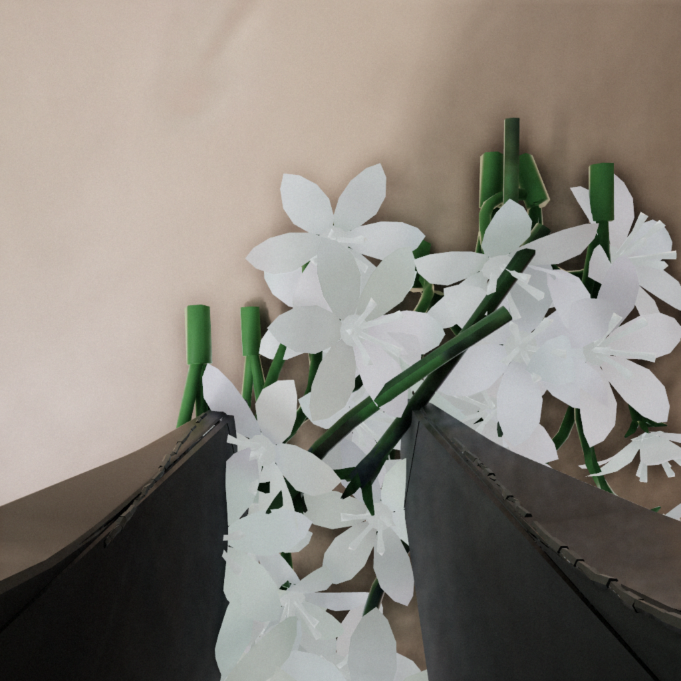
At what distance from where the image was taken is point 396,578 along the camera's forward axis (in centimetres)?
10.2

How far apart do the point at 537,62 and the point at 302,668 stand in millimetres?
108

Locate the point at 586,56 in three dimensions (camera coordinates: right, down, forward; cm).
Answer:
(4.4, -5.1, 11.3)

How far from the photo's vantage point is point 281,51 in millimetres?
113

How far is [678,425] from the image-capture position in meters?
0.12

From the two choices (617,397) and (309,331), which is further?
(617,397)

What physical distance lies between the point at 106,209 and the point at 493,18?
0.256ft

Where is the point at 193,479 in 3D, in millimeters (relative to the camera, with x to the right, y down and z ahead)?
(-16, 15, 69)

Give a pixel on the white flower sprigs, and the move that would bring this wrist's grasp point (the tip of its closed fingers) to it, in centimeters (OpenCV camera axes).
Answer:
(342,299), offset (0.3, -1.4, -1.7)

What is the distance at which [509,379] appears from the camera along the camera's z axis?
0.316ft

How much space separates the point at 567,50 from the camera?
0.11 m

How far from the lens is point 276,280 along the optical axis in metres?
0.11

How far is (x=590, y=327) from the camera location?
0.309 ft

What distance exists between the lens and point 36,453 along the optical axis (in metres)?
0.13

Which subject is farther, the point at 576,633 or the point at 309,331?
the point at 309,331

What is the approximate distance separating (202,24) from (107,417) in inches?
2.96

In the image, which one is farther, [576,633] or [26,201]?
[26,201]
